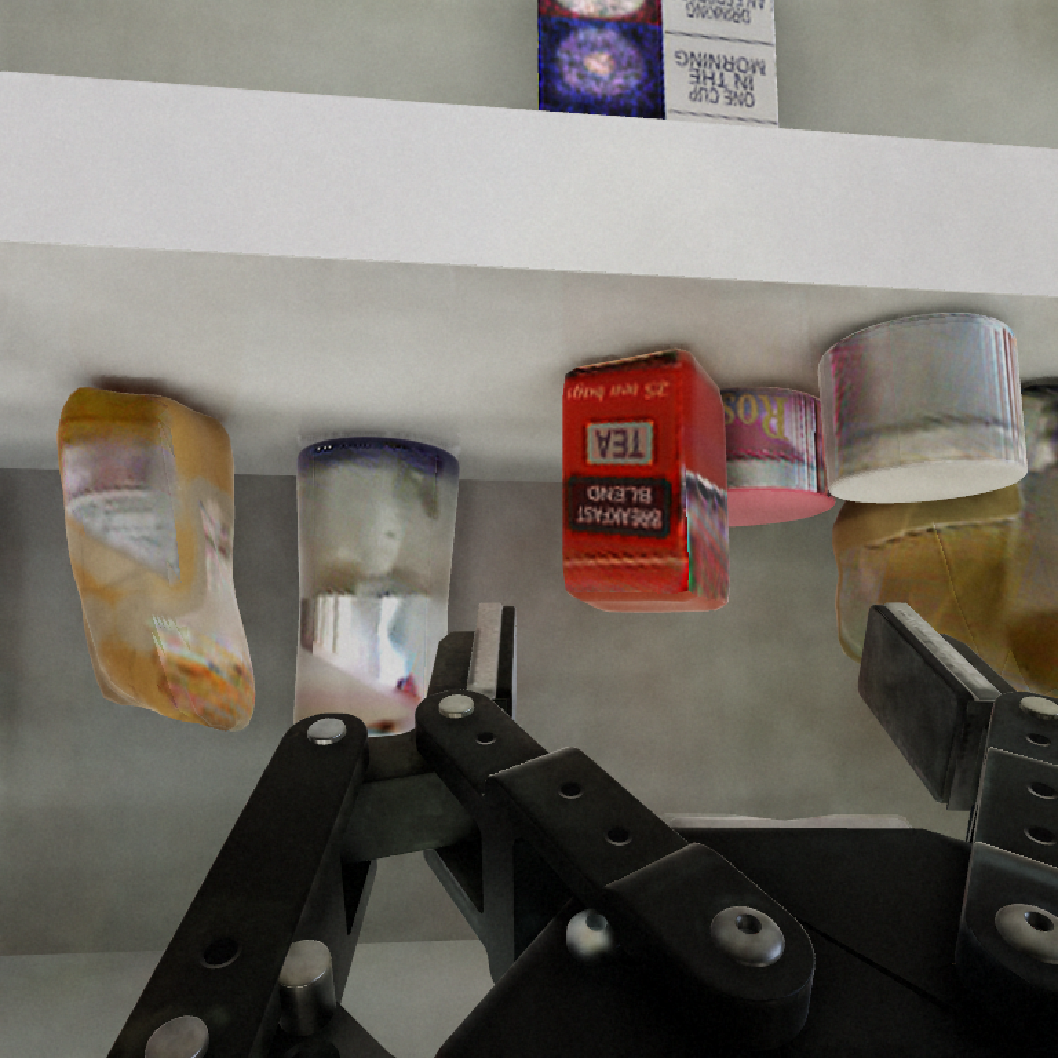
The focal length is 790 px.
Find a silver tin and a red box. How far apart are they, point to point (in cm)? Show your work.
Silver tin: at (861, 400), depth ~ 19.9 cm
Red box: at (634, 466), depth ~ 21.2 cm
Gap across the image ~ 5.8 cm
Depth gap = 21.2 - 19.9 = 1.3 cm
Distance = sqrt(gap across the image**2 + depth gap**2) = sqrt(5.8**2 + 1.3**2) = 5.9 cm
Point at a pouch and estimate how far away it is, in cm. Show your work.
Pixel: (150, 628)
Opposite edges: (139, 394), (169, 717)
Apparent size = sqrt((169 - 139)**2 + (717 - 394)**2) = 324 px
True size ~ 9.4 cm
Depth = focal length * true size / apparent size = 790 * 9.4 / 324 = 22.9 cm
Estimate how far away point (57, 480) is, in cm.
35.1
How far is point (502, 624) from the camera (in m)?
0.151
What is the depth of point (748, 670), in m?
0.369
